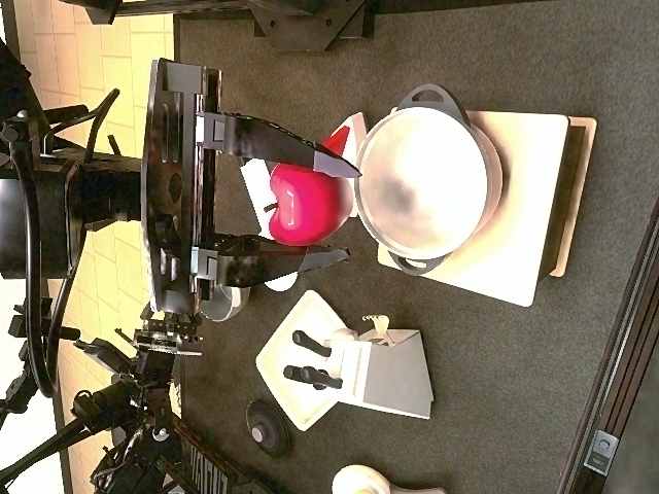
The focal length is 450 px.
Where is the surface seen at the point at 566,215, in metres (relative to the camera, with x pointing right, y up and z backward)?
(0.223, 0.030, -0.424)

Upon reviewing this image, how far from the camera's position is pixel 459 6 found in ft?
1.521

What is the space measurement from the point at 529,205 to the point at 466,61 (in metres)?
0.199

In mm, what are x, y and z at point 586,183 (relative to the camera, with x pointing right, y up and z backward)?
(238, 59, -419)

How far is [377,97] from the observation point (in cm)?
54.3

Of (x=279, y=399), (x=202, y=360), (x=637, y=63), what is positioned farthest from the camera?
(x=202, y=360)

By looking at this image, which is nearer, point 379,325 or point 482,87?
point 482,87

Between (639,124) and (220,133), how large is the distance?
0.353 metres

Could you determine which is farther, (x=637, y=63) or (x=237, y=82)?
(x=237, y=82)

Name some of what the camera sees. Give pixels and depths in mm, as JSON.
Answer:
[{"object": "toy paring knife", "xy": [299, 336], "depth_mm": 484}, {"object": "toy kitchen knife", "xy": [312, 374], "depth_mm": 458}, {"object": "toy fork", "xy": [381, 321], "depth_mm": 519}, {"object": "cream pot", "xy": [429, 206], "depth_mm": 400}, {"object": "white knife block", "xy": [388, 376], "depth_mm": 506}, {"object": "black lid", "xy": [270, 442], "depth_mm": 800}]

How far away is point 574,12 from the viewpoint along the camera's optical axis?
39.9 cm

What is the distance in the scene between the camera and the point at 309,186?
0.266 meters

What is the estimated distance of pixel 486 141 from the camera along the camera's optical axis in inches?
13.24

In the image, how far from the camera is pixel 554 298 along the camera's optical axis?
45.6 centimetres

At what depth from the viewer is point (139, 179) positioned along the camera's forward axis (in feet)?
0.804

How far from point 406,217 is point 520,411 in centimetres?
27.0

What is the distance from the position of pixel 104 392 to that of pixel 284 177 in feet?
3.471

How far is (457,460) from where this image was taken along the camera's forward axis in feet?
1.868
